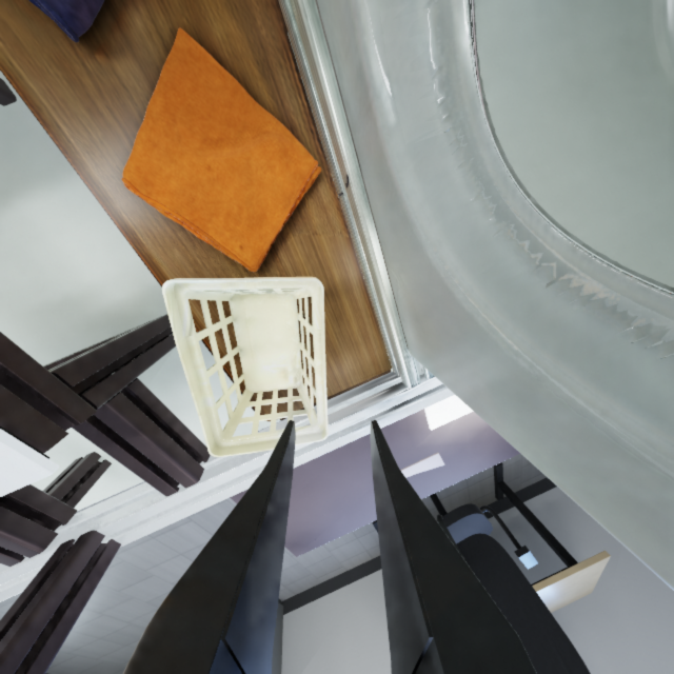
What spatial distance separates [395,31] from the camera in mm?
87

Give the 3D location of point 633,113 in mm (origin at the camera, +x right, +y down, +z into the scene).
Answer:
(130, -98, 90)

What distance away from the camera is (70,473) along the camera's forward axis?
331mm

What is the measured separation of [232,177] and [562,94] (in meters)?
0.18

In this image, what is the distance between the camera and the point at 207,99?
0.14 meters

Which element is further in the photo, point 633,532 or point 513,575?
point 513,575

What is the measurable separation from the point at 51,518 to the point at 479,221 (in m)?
0.49

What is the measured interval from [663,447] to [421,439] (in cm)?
54.1

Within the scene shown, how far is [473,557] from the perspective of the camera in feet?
3.72

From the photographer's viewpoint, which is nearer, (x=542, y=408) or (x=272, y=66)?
(x=542, y=408)

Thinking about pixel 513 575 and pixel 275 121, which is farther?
pixel 513 575

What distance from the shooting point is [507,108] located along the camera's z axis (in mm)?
88

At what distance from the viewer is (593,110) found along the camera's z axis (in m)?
0.09

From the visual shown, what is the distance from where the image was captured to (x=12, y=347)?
0.439ft

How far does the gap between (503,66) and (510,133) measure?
0.082 feet

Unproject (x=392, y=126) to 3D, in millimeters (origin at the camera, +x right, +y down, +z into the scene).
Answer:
(27, -102, 100)

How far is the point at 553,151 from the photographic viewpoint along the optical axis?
8.9 centimetres
